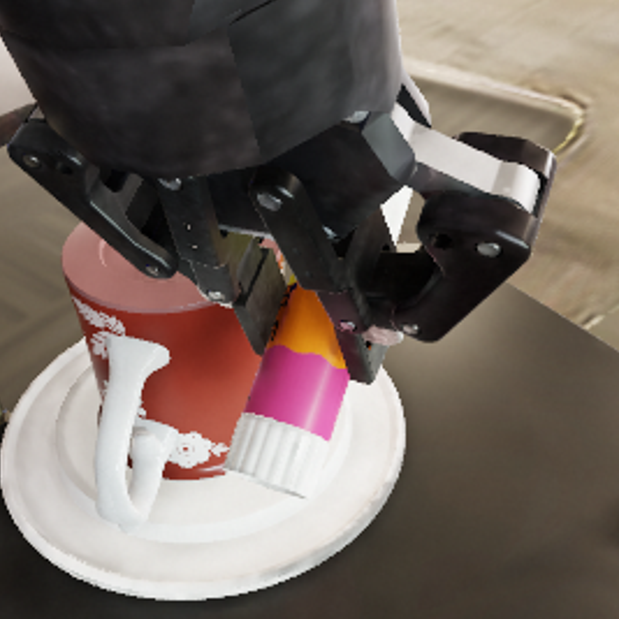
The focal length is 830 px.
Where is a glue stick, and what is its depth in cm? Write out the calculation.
Pixel: (281, 434)
Endpoints: (257, 373), (342, 403)
Apparent span = sqrt((342 - 257)**2 + (403 - 373)**2) = 90 px
Real span ~ 2.9 cm
Depth = focal length * real span / apparent span = 830 * 2.9 / 90 = 26.7 cm
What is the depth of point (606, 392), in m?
0.416
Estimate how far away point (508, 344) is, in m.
0.449
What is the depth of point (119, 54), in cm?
13.0
